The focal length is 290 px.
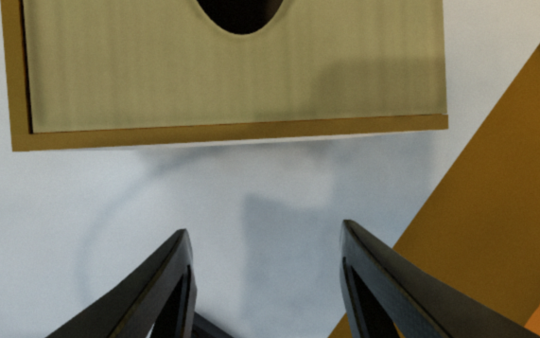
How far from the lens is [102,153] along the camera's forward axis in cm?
15.1

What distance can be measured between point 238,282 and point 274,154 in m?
0.075

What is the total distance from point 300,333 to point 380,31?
160 millimetres

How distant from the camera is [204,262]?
160 mm

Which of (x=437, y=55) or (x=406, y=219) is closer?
(x=437, y=55)

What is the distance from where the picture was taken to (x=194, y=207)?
158 millimetres

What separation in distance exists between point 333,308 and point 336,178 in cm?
7.5

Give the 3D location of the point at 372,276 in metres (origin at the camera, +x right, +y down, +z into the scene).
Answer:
(0.026, 0.027, 0.074)

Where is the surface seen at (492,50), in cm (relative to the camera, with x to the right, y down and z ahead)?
(13.3, -7.1, 17.4)

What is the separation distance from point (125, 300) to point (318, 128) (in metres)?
0.061

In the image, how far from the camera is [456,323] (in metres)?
0.051

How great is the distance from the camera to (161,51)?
73mm

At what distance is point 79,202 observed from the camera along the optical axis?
0.495 feet

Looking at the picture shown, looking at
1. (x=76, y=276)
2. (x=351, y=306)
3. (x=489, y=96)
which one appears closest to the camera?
(x=351, y=306)

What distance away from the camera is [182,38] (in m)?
0.074

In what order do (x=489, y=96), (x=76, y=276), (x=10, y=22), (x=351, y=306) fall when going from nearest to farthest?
1. (x=10, y=22)
2. (x=351, y=306)
3. (x=76, y=276)
4. (x=489, y=96)

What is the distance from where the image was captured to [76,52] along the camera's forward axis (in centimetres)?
7.1

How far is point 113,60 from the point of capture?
0.235 ft

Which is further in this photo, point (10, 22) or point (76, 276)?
point (76, 276)

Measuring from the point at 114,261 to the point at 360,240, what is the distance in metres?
0.134

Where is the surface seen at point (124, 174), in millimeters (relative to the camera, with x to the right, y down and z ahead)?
(-79, 3, 153)

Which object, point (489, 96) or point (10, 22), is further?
point (489, 96)

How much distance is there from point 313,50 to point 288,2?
1.4cm
